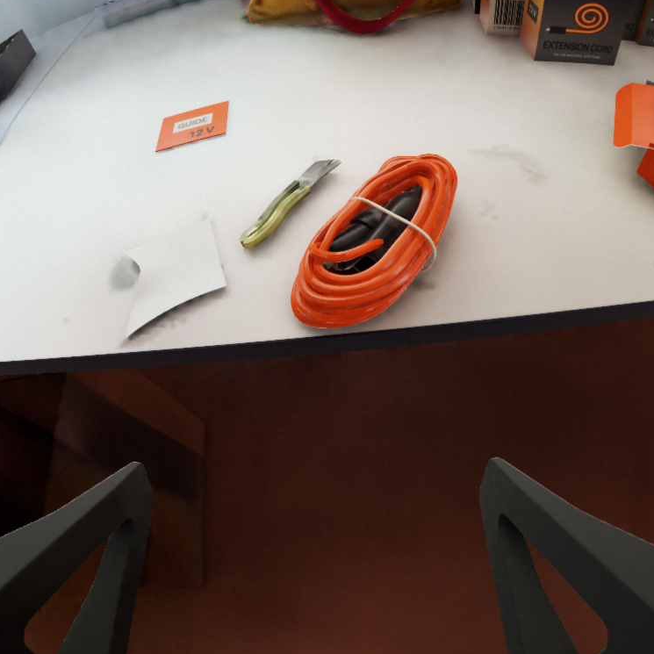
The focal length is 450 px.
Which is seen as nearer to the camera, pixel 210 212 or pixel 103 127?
pixel 210 212

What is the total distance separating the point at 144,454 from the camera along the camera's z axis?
2.470ft

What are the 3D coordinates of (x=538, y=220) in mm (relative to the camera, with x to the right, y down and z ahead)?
(156, -78, 303)

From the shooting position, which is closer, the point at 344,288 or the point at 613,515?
the point at 344,288

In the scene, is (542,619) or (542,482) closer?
(542,619)

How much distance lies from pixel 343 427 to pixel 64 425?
633 millimetres

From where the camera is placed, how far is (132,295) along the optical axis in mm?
327

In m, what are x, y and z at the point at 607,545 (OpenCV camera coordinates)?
(0.047, 0.037, 0.060)

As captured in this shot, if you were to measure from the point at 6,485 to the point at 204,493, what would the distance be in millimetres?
501

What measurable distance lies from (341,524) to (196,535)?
1.067 ft

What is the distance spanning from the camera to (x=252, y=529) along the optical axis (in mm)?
941

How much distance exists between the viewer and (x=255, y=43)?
47.7cm

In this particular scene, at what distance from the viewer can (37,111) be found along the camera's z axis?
512 mm

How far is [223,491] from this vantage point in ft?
3.245

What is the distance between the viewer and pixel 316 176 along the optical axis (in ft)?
1.113

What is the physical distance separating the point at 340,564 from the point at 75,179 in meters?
0.861

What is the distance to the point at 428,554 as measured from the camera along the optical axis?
2.831 ft
